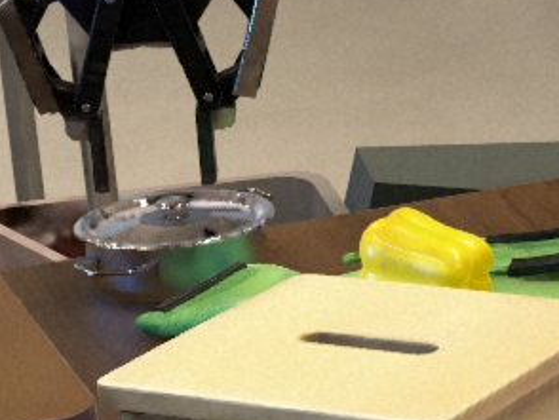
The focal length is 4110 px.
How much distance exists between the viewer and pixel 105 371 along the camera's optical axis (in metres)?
1.906

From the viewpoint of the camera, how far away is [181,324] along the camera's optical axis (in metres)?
1.935

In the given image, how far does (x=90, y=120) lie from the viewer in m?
2.009

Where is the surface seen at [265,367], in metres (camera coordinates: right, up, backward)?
(-0.005, -0.058, -1.523)

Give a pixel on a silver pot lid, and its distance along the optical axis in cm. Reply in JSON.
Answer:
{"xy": [154, 223], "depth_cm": 202.2}

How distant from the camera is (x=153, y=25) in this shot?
199.4 cm

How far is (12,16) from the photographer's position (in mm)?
1987

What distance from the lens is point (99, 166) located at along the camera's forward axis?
201.4 cm

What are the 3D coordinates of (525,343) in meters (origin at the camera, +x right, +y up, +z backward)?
(0.091, -0.049, -1.528)

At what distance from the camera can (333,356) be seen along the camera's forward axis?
153.0cm

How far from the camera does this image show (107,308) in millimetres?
2002

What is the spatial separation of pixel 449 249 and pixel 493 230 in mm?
173
